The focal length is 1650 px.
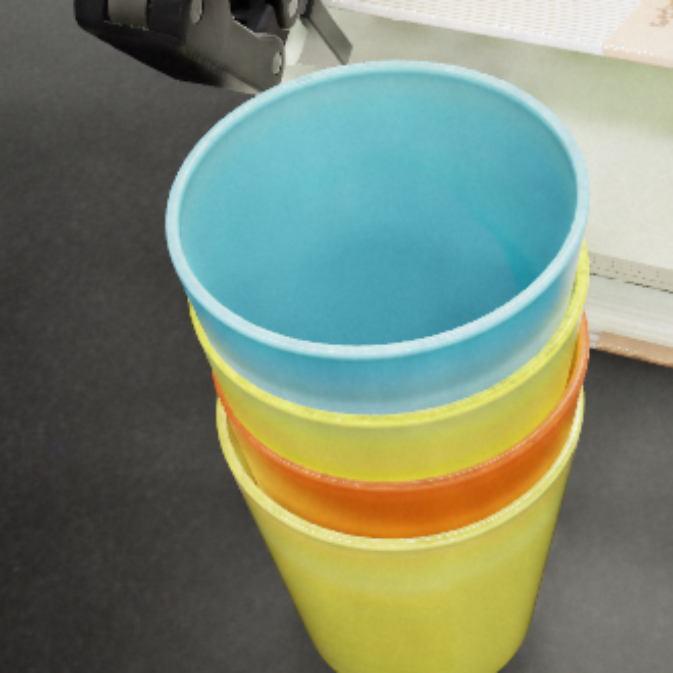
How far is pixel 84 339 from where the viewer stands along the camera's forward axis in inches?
19.09

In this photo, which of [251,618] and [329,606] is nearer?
[329,606]

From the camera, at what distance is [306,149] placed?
0.340m

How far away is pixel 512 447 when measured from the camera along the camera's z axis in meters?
0.315

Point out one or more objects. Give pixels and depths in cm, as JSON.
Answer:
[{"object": "blue cup", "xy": [321, 200], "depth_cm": 34.9}, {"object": "orange cup", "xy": [441, 496], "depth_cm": 31.5}, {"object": "yellow cup", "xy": [361, 437], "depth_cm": 30.0}]

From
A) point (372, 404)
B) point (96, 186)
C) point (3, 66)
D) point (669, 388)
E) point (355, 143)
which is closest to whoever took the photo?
point (372, 404)

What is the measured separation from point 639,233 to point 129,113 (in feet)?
0.629

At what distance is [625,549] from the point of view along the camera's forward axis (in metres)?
0.420

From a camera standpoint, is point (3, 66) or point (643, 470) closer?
point (643, 470)

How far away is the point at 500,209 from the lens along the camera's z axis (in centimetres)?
34.1

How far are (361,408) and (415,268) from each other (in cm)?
7.4

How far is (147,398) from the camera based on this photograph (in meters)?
0.467

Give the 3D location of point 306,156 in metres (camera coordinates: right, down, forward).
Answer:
(-0.006, -0.037, 0.341)

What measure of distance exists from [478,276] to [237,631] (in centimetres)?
11.8

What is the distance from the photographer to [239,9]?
0.399 meters

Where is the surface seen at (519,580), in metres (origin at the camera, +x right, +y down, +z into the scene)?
(0.039, 0.053, 0.357)

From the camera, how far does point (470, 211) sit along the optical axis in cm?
34.7

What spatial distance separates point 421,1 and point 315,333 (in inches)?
3.91
